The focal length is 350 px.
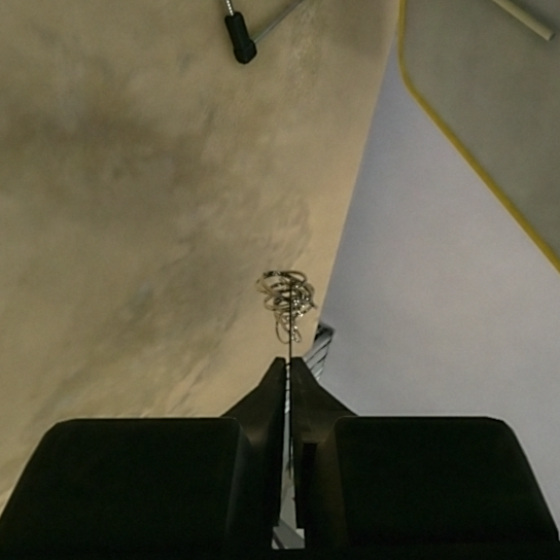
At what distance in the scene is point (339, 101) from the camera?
0.908 ft

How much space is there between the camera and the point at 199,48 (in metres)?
0.170

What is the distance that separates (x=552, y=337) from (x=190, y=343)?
357 millimetres

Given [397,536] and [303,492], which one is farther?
[303,492]

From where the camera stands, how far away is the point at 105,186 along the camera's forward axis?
0.539 ft

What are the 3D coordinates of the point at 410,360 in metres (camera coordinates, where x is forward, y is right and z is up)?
(0.457, 0.179, -0.110)

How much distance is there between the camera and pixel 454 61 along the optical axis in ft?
0.693

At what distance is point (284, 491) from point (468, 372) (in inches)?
20.61

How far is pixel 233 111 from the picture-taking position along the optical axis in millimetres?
201

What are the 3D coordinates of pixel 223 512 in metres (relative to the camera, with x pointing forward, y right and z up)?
(0.032, -0.005, -0.022)

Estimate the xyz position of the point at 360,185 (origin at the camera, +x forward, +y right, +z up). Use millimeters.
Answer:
(422, 101, 113)

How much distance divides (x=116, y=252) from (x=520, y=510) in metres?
0.187

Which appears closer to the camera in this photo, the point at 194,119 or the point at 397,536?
the point at 397,536

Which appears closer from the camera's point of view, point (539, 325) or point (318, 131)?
point (318, 131)

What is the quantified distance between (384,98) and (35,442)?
0.410 m

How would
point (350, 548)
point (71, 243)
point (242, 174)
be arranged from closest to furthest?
point (350, 548) → point (71, 243) → point (242, 174)

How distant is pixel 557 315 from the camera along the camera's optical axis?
0.329 m

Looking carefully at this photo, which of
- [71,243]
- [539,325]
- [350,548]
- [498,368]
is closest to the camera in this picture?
[350,548]

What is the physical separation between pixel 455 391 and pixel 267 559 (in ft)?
1.569

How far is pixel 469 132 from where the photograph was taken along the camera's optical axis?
22.0cm

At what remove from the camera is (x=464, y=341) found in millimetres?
400

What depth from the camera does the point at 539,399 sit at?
36.5 centimetres

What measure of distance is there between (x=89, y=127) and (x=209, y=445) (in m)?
0.153
